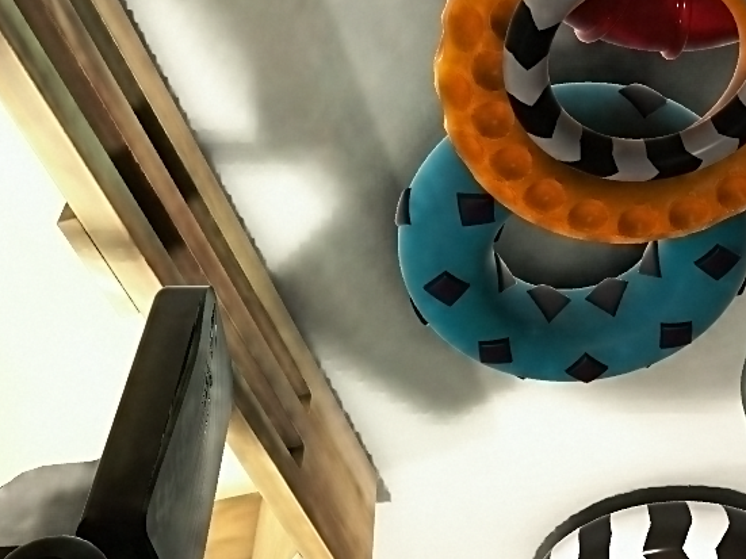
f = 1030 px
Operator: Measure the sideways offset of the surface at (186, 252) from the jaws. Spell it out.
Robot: seventy-one millimetres to the left
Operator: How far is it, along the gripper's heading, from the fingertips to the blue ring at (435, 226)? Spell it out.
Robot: ninety-four millimetres
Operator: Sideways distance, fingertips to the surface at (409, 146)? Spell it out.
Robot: sixteen millimetres to the left
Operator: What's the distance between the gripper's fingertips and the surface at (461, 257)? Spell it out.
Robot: one hundred twenty millimetres
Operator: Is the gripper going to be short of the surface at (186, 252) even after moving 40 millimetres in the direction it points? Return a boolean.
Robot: true
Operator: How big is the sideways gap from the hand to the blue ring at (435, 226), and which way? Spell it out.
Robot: nine millimetres to the left
